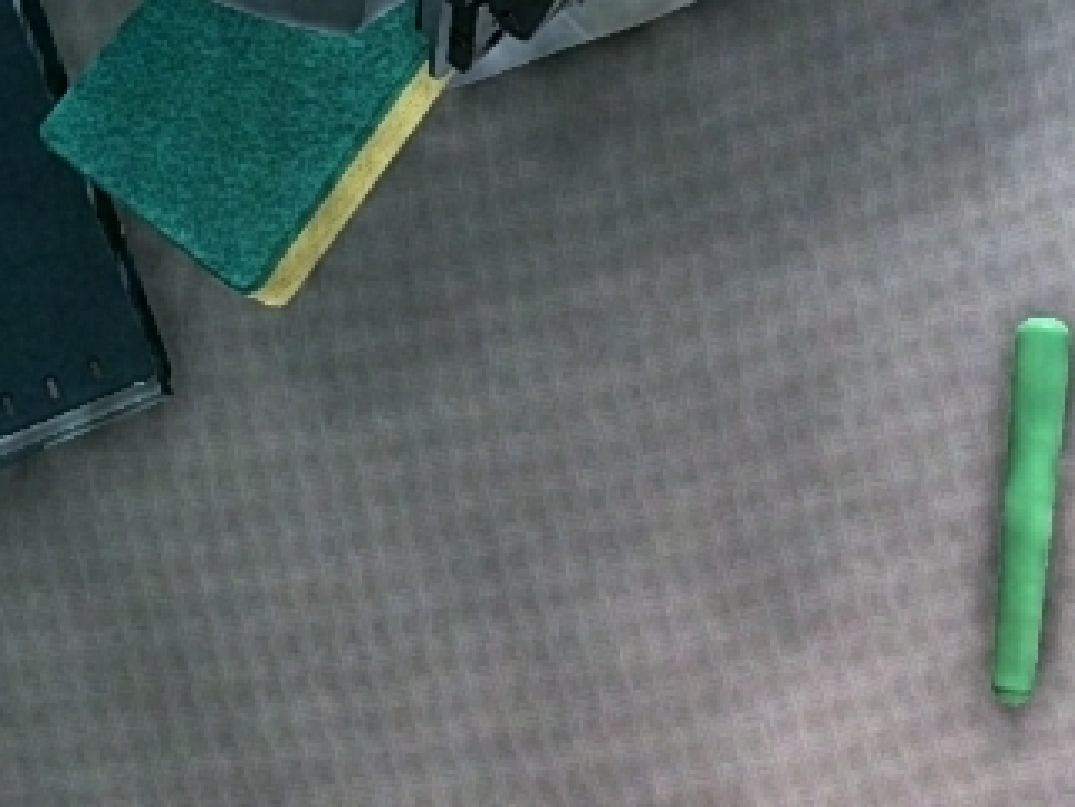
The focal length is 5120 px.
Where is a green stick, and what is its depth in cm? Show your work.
Position in the image: (1019, 614)
Edges: (1012, 703), (1044, 318)
Apparent size = √((1044 − 1012)² + (703 − 318)²) = 386 px
True size ≈ 9.4 cm
Depth = focal length × true size ÷ apparent size = 5120 × 9.4 ÷ 386 = 124.7 cm
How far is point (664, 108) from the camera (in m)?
1.27
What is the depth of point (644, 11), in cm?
127.0
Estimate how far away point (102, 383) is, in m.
1.28
